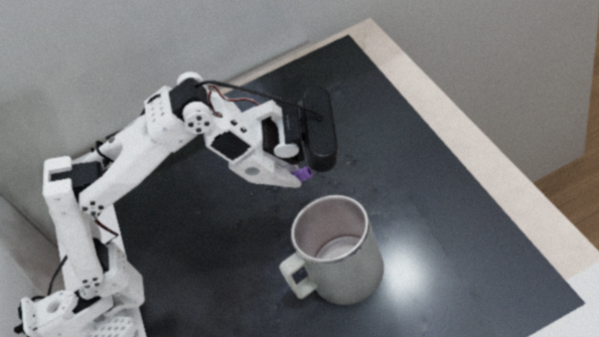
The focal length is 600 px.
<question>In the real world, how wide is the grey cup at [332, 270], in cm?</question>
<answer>about 11.1cm</answer>
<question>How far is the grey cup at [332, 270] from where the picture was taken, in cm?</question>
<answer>about 64.7cm</answer>
